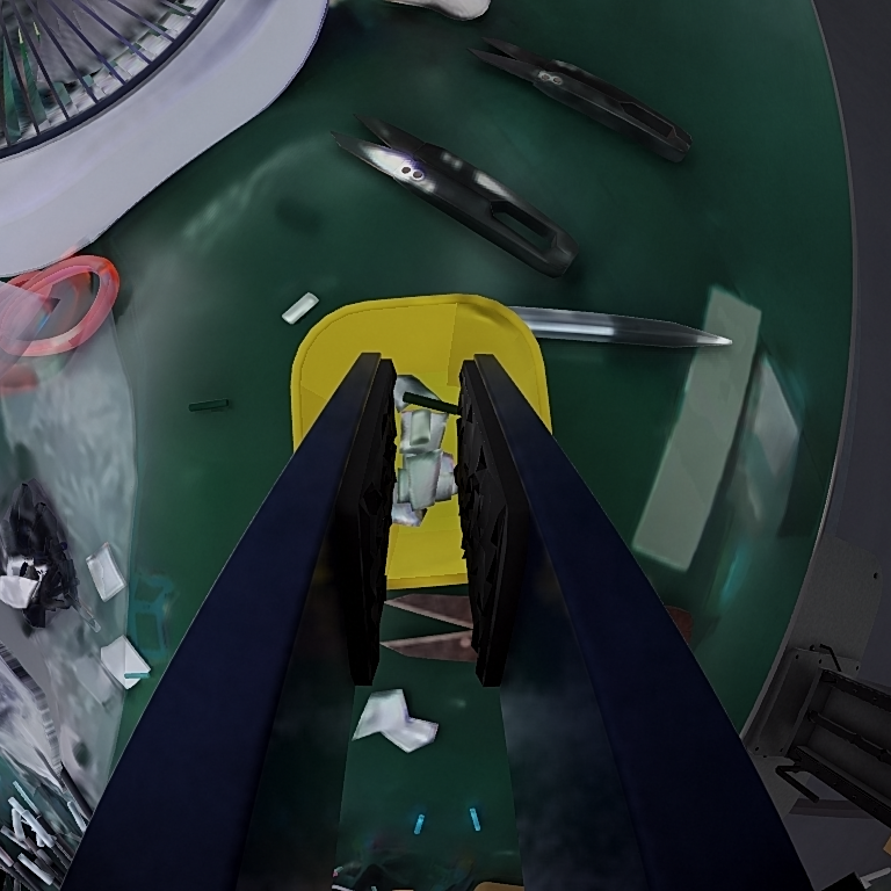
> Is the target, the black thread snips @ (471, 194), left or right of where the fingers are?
right
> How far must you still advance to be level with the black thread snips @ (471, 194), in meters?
0.089 meters
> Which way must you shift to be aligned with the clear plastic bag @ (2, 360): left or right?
left
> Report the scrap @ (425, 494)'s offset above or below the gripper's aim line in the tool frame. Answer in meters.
0.036 meters down
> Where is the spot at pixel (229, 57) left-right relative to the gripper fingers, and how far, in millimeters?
75 millimeters left
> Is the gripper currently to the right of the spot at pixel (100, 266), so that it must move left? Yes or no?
yes
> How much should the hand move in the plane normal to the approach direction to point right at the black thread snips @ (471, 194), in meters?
0.016 meters right; 0.049 meters up
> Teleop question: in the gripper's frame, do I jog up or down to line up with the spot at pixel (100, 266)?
up
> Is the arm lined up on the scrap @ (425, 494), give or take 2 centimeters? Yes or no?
no
